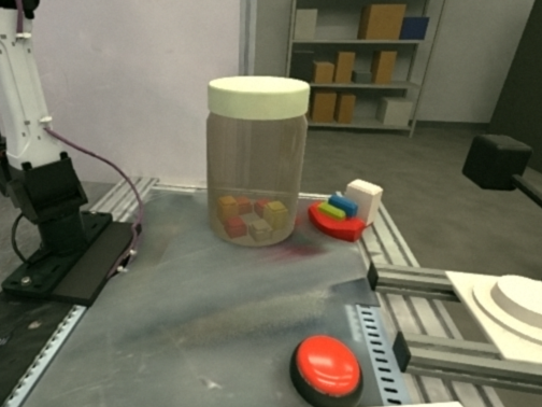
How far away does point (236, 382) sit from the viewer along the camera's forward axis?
34.9cm

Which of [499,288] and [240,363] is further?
[499,288]

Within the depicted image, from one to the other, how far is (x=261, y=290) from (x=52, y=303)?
28.8 centimetres

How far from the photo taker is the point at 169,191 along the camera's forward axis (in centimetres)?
69.4

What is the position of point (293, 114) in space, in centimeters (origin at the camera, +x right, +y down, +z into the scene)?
(2.7, -12.7, 45.2)

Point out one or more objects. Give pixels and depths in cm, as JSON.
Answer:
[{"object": "red button", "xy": [332, 378], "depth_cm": 33.7}, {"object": "toy brick boat", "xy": [347, 216], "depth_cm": 59.9}]

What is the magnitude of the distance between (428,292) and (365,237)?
144 mm

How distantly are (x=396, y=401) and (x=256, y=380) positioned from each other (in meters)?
0.147

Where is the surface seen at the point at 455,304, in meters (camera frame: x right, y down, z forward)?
(0.780, 0.429, 1.610)

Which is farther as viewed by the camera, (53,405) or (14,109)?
(14,109)

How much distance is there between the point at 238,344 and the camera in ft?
1.274

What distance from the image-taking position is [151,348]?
0.365 meters

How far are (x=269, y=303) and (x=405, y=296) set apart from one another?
0.201 metres

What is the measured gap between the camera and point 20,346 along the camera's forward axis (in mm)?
338

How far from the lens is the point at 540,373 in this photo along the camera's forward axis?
1.260 feet

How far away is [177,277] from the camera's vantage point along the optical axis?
18.39 inches

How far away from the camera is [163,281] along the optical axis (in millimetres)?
456

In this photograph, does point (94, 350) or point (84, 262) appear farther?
point (84, 262)
